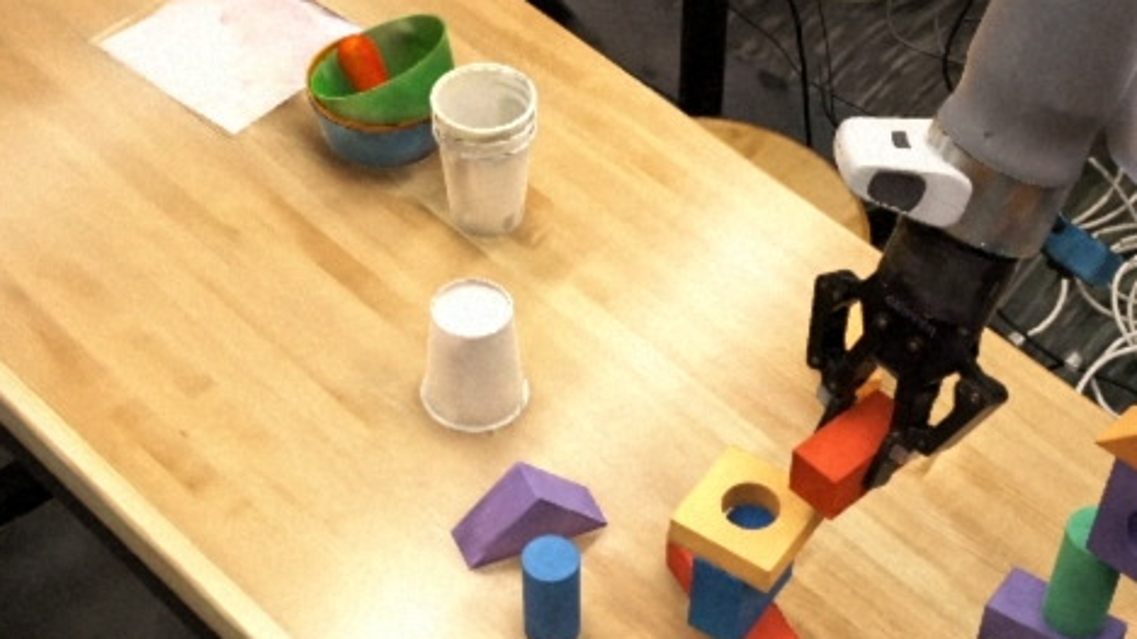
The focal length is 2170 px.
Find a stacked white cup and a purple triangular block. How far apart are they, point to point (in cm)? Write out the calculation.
Stacked white cup: pixel (504, 98), depth ≈ 166.8 cm
Purple triangular block: pixel (557, 501), depth ≈ 148.7 cm
Gap in the image plane ≈ 32.1 cm
Depth gap = 166.8 - 148.7 = 18.1 cm
Straight-line distance = √(gap in the image plane² + depth gap²) = √(32.1² + 18.1²) = 36.9 cm
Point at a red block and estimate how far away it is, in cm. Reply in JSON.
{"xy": [827, 455], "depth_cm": 130.8}
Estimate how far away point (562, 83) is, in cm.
182.0
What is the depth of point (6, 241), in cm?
167.6
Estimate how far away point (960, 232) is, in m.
1.204
